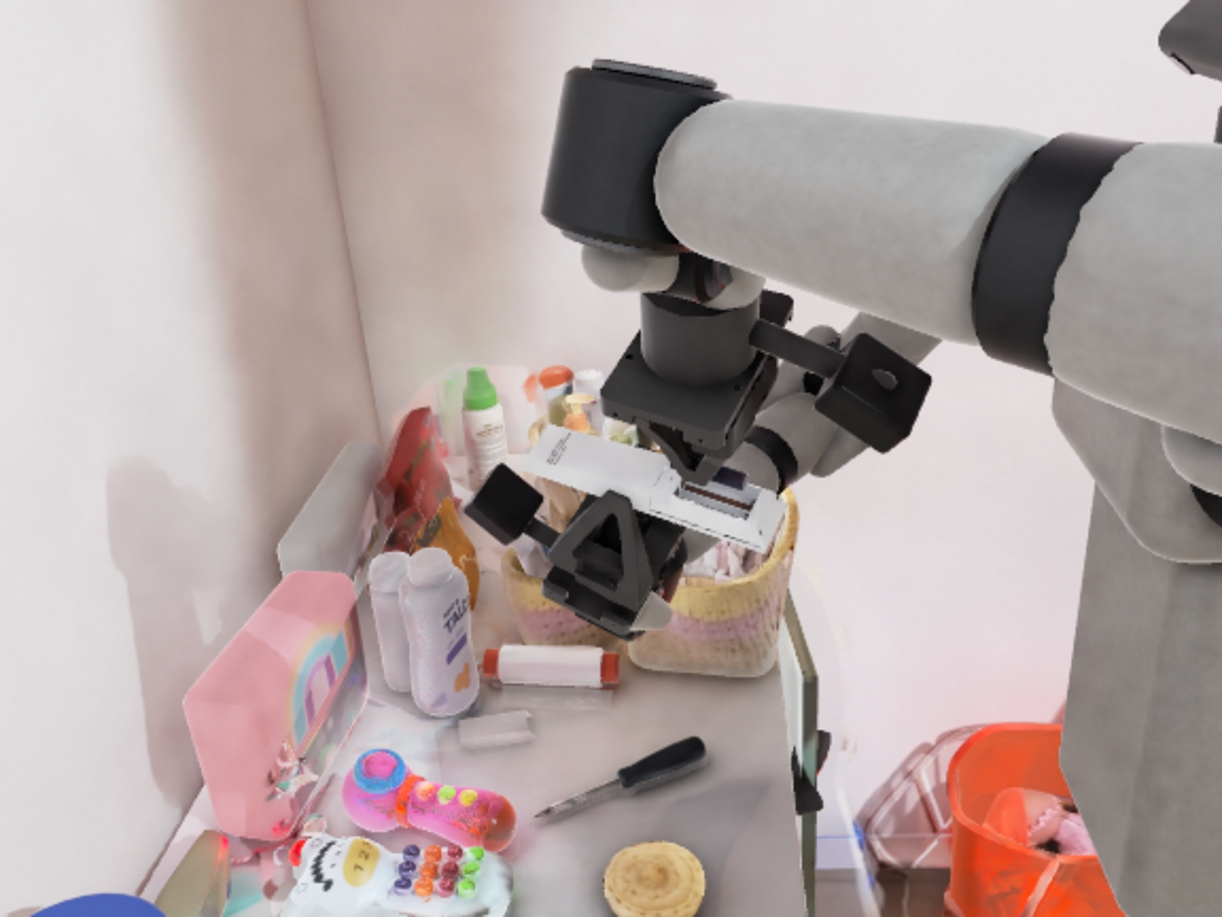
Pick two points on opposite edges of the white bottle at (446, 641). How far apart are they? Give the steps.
Physical span ≈ 5.7 cm
Endpoints: (409, 646), (470, 639)
Apparent span = sqrt((470 - 409)^2 + (646 - 639)^2) = 61 px
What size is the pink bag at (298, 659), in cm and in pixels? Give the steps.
Physical span ≈ 22.9 cm
Endpoints: (212, 808), (347, 575)
Apparent span = sqrt((347 - 212)^2 + (808 - 575)^2) = 269 px
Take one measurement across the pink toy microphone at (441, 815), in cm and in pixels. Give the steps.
Physical span ≈ 14.5 cm
Endpoints: (345, 776), (509, 842)
Apparent span = sqrt((509 - 345)^2 + (842 - 776)^2) = 177 px
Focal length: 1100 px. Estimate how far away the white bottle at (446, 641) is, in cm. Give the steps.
Depth = focal length * physical span / apparent span = 1100 * 5.7 / 61 = 102.8 cm
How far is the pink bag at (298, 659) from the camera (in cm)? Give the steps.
Depth = focal length * physical span / apparent span = 1100 * 22.9 / 269 = 93.6 cm
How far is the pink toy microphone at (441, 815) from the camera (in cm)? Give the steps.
Depth = focal length * physical span / apparent span = 1100 * 14.5 / 177 = 90.1 cm
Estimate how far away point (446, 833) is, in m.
0.877
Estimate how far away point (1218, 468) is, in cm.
27.2
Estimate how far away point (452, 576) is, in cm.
99.9
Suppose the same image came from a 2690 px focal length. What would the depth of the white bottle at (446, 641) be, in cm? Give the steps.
Depth = focal length * physical span / apparent span = 2690 * 5.7 / 61 = 251.4 cm
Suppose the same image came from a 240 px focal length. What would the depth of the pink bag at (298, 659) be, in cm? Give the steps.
Depth = focal length * physical span / apparent span = 240 * 22.9 / 269 = 20.4 cm
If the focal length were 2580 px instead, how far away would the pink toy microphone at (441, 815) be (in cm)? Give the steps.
Depth = focal length * physical span / apparent span = 2580 * 14.5 / 177 = 211.4 cm
